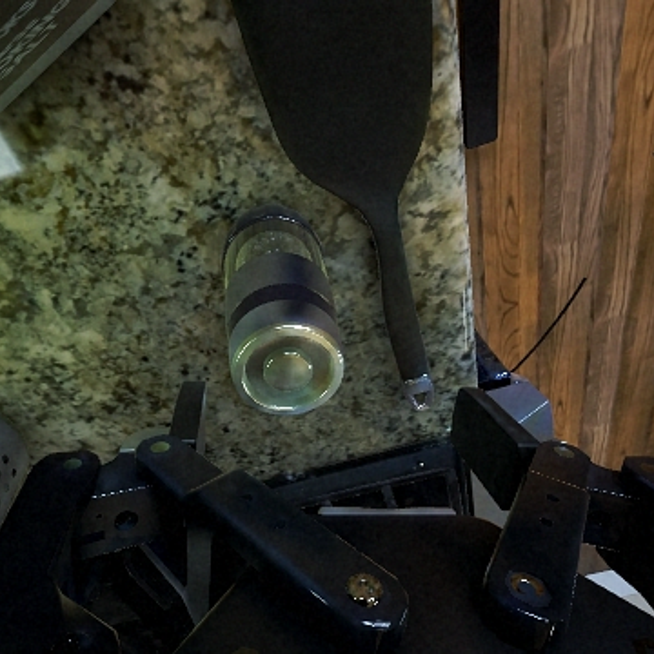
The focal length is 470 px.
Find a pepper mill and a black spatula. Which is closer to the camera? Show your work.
Pepper mill: at (258, 251), depth ≈ 23.1 cm
Black spatula: at (351, 131), depth ≈ 27.4 cm
Comparison: 23.1 < 27.4
Closer: pepper mill
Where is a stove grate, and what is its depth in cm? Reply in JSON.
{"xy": [324, 500], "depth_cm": 44.4}
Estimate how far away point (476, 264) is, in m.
1.365
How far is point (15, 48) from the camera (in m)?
0.182
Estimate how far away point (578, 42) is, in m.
1.075
